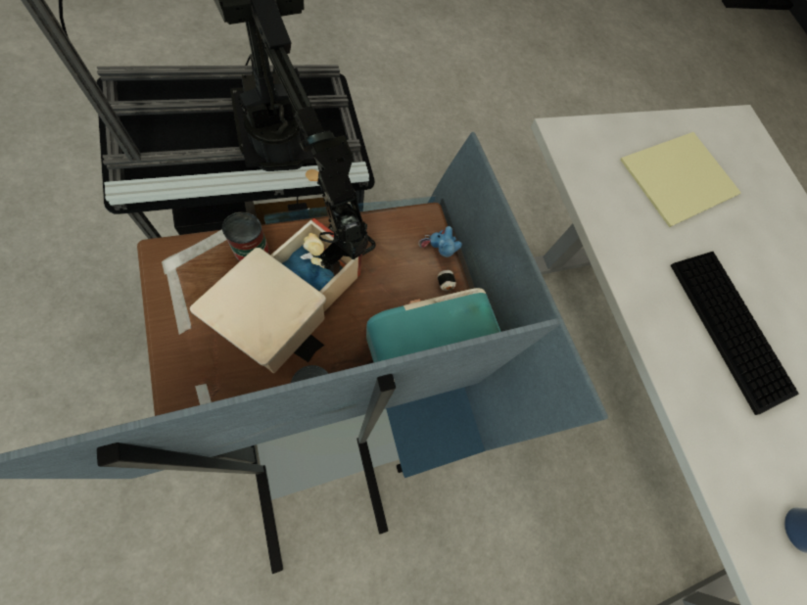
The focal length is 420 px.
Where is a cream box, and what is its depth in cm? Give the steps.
Pixel: (268, 305)
Opposite edges: (222, 277), (318, 349)
Size in pixels = √((318 - 222)² + (349 - 277)²) = 120 px
Real size ≈ 20.0 cm
Distance from the camera = focal length × real size / size in pixels = 420 × 20.0 / 120 = 70.0 cm
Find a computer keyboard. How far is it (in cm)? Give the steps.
Pixel: (697, 277)
Opposite edges: (693, 257), (777, 405)
Size in pixels = √((777 - 693)² + (405 - 257)²) = 170 px
Real size ≈ 35.5 cm
Distance from the camera = focal length × real size / size in pixels = 420 × 35.5 / 170 = 87.7 cm
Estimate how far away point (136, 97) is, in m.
0.89
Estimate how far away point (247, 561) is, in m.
1.18
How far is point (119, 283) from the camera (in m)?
1.35
